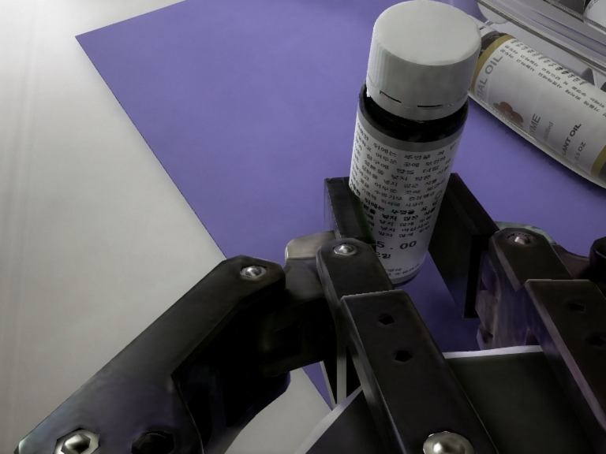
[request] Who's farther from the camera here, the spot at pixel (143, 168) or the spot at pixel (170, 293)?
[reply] The spot at pixel (143, 168) sits farther back.
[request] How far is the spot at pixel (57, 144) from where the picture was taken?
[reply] Its depth is about 23.0 cm.
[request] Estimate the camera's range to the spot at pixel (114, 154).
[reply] Somewhere near 22.8 cm.
